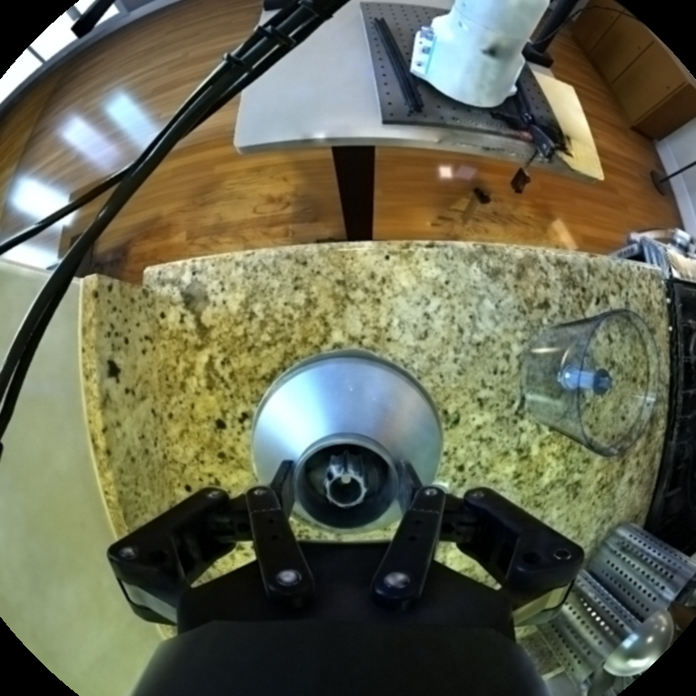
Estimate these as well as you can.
1. Compared with the grey cone located at (x=365, y=393), is the grate located at (x=677, y=356) closer to the camera?
Options: Yes | No
No
2. Compared with point (x=399, y=543), is point (x=391, y=464) closer to the camera?
Options: No | Yes
No
3. Compared with the clear container located at (x=579, y=344), is point (x=401, y=55) closer to the camera?
Options: No | Yes
No
4. Compared with point (x=505, y=571), is point (x=254, y=92) closer to the camera?
Options: Yes | No
No
